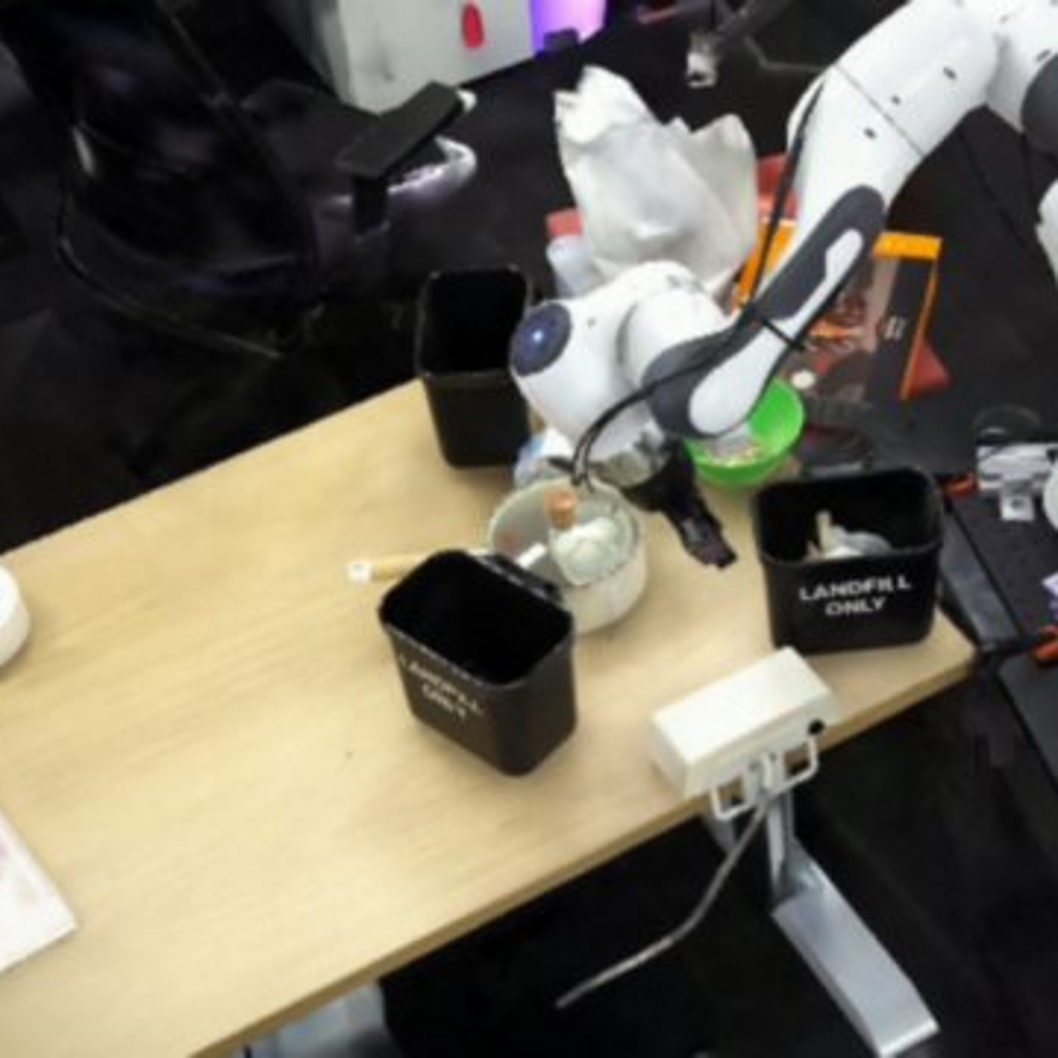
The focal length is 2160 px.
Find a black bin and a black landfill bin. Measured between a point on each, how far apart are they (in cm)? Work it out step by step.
Black bin: pixel (518, 650), depth ≈ 222.0 cm
Black landfill bin: pixel (818, 601), depth ≈ 217.6 cm
Gap in the image plane ≈ 30.9 cm
Depth gap = 222.0 - 217.6 = 4.4 cm
Straight-line distance = sqrt(gap in the image plane^2 + depth gap^2) = sqrt(30.9^2 + 4.4^2) = 31.2 cm
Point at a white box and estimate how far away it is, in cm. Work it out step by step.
Location: (715, 756)
Edges: (667, 777), (834, 694)
Span in pixels = sqrt((834 - 667)^2 + (777 - 694)^2) = 186 px
Real span ≈ 18.8 cm
Depth = focal length * real span / span in pixels = 2160 * 18.8 / 186 = 218.3 cm
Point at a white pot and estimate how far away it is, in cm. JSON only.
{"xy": [615, 589], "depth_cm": 227.9}
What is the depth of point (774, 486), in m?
2.217
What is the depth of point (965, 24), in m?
1.763
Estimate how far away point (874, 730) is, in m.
3.133
